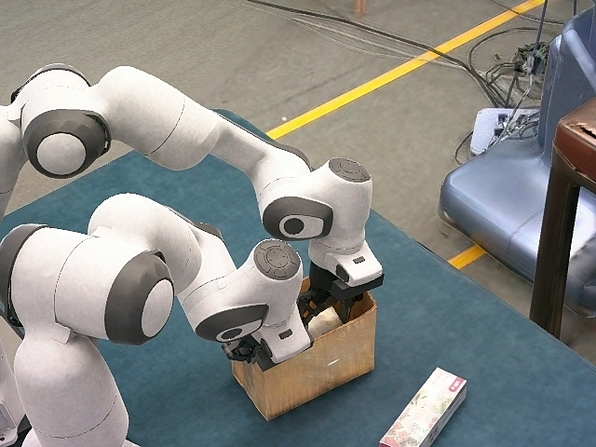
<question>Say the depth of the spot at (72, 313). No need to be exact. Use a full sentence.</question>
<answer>The spot at (72, 313) appears at a camera distance of 1.4m.</answer>
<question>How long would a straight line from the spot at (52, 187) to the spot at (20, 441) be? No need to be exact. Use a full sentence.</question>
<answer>From the spot at (52, 187) to the spot at (20, 441) it is 1.7m.</answer>
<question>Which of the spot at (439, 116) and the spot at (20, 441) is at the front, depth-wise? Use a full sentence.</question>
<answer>Between the spot at (439, 116) and the spot at (20, 441), the one closer to the camera is the spot at (20, 441).</answer>
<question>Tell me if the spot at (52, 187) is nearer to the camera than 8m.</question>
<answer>yes</answer>
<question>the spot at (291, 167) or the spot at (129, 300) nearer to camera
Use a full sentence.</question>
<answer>In this photo, of the spot at (291, 167) and the spot at (129, 300), the one closer to the camera is the spot at (129, 300).</answer>
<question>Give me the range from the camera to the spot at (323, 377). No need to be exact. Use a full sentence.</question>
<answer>The spot at (323, 377) lies at roughly 2.1m from the camera.</answer>
